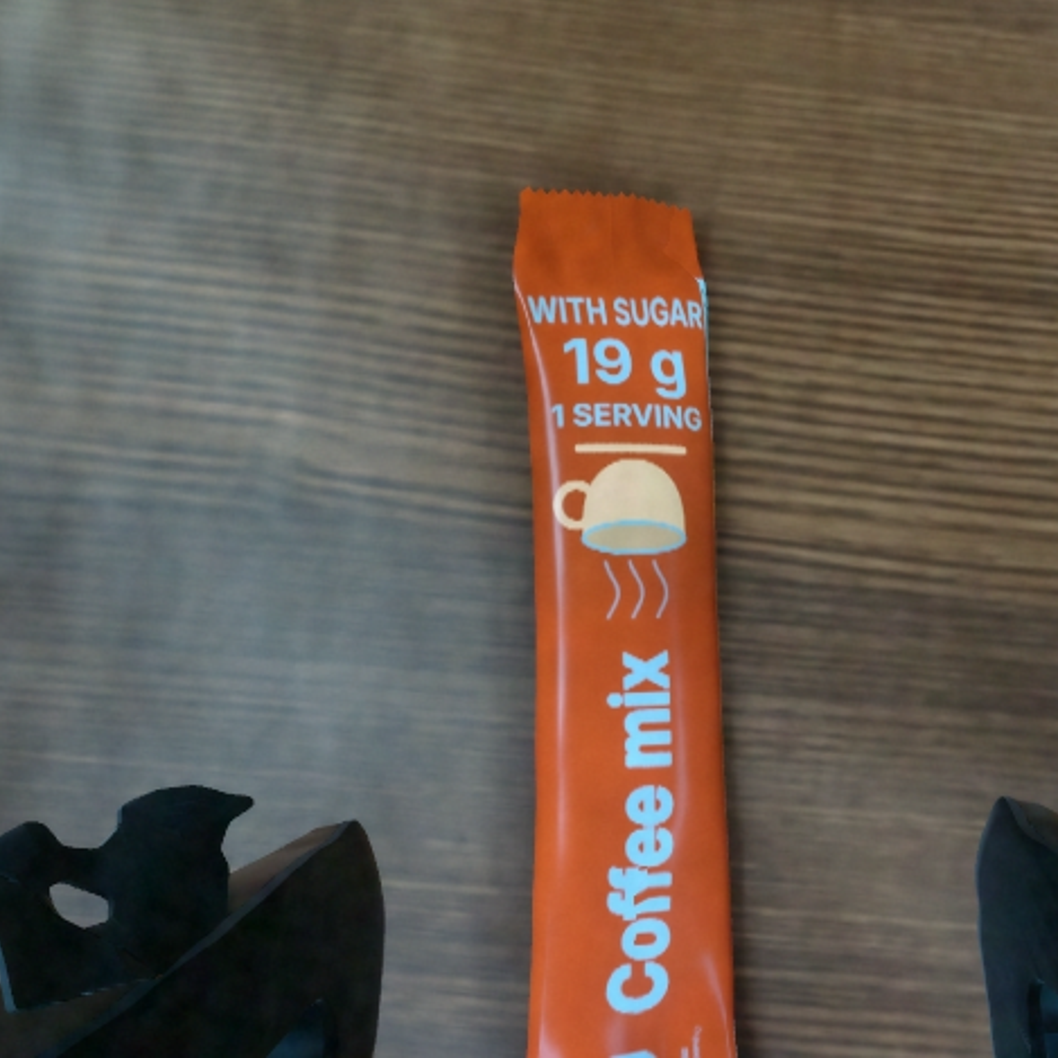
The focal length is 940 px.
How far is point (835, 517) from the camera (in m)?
0.15
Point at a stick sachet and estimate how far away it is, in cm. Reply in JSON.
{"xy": [616, 867], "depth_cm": 13.2}
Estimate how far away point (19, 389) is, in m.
0.15
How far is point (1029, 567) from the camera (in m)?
0.15
